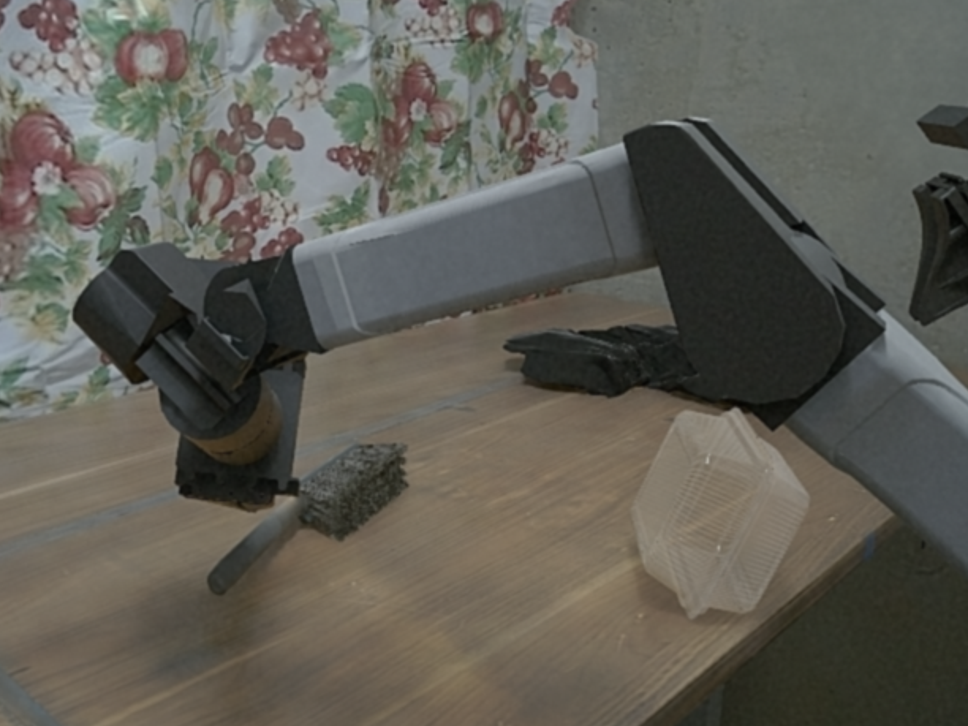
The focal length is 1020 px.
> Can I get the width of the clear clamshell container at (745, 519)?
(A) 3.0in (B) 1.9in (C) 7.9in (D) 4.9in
D
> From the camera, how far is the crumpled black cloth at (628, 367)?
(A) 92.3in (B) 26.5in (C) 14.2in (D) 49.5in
D
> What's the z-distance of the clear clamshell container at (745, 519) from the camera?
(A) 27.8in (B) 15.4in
A
